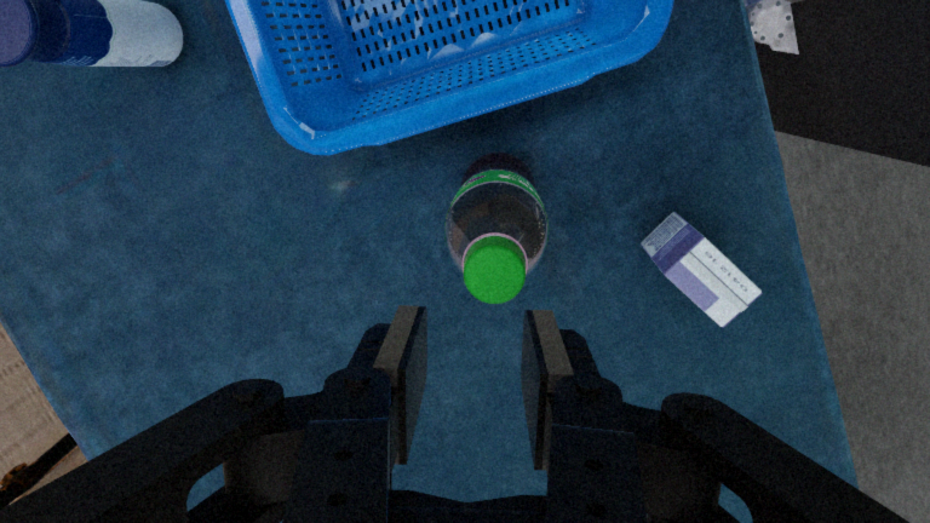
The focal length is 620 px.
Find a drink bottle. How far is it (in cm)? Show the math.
Location: (515, 208)
Endpoints: (448, 211), (547, 215)
Size in pixels = sqrt((547 - 448)^2 + (215 - 211)^2) = 99 px
Real size ≈ 5.8 cm
Distance = focal length * real size / size in pixels = 620 * 5.8 / 99 = 36.3 cm
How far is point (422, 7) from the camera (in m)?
0.48
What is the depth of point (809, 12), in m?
0.58
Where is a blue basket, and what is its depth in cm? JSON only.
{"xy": [326, 101], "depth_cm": 45.3}
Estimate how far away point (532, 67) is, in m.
0.39
